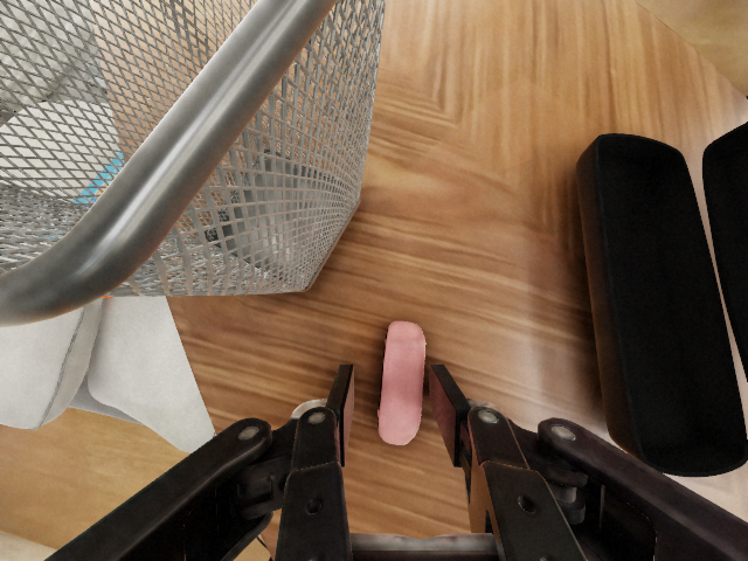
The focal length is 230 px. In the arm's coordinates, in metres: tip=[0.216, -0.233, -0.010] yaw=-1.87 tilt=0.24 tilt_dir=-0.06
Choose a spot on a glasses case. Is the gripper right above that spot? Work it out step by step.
Glasses case: at (664, 311)
Where the gripper would land: (390, 378)
Gap right in the image ≈ 0.151 m
Gap up in the image ≈ 0.035 m
Image right, in the arm's axes = (cos(yaw), sin(yaw)) = (cos(-1.87), sin(-1.87)) = (-0.295, -0.956)
Image up, in the arm's axes = (-sin(yaw), cos(yaw)) = (0.956, -0.295)
Move = gap right · image right + gap up · image up = 0.151 · (-0.295, -0.956) + 0.035 · (0.956, -0.295) = (-0.011, -0.155) m
Target = tip + move = (0.216, -0.233) + (-0.011, -0.155) = (0.205, -0.388) m
Length of the move = √((-0.011)² + (-0.155)²) = 0.155 m
Lined up (within 0.02 m)? 0.155 ≥ 0.02, so no
